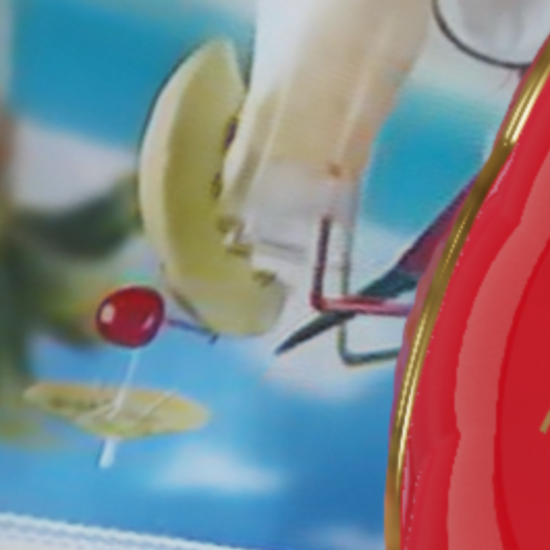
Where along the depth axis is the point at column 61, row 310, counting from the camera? 210mm
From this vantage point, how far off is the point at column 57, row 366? 211mm
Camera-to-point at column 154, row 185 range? 213mm
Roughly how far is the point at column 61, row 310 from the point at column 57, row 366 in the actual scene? 8mm
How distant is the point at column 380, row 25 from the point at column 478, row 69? 19mm
